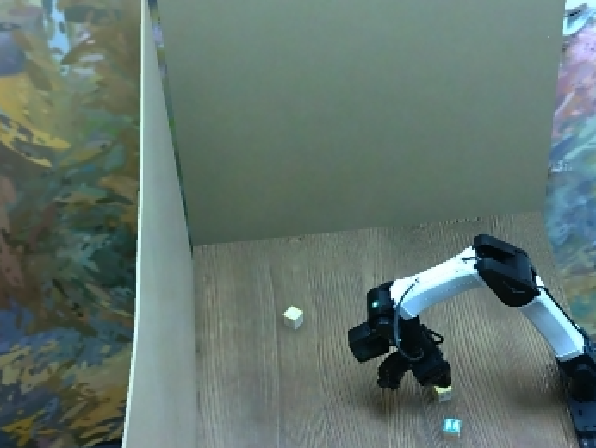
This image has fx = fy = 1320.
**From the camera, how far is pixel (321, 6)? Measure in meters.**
2.60

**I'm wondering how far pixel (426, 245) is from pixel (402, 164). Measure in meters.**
0.20

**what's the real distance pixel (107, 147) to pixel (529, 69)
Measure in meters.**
0.91

